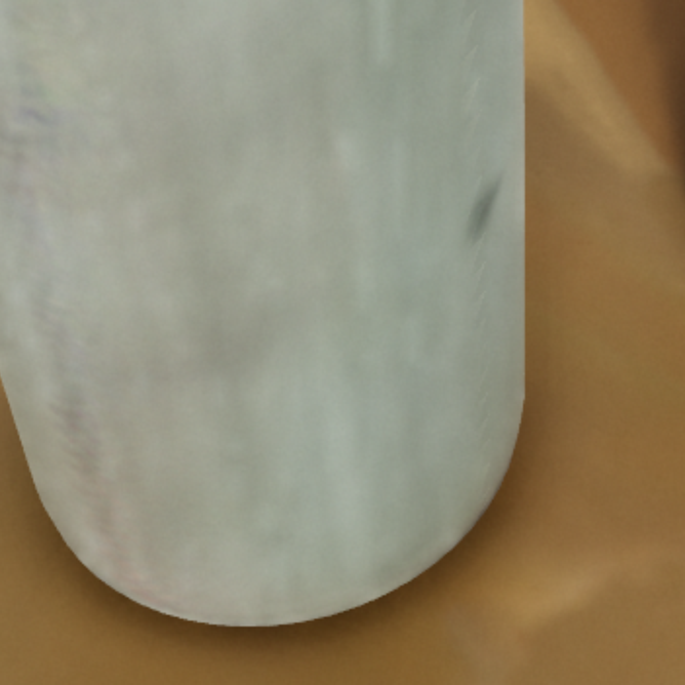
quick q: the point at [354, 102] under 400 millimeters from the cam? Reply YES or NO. YES.
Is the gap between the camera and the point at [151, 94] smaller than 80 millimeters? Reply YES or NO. NO.
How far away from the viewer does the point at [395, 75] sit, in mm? Around 173 millimeters.
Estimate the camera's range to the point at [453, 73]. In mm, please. Around 180 millimeters.
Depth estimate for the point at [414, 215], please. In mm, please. Around 187 millimeters.
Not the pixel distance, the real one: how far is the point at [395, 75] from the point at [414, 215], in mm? Around 17 millimeters.
